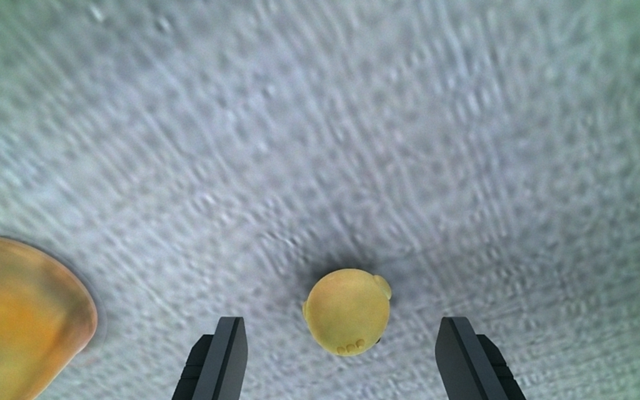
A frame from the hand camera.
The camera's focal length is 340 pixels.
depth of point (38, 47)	111 millimetres.
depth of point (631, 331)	168 millimetres.
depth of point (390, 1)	104 millimetres.
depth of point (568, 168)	130 millimetres.
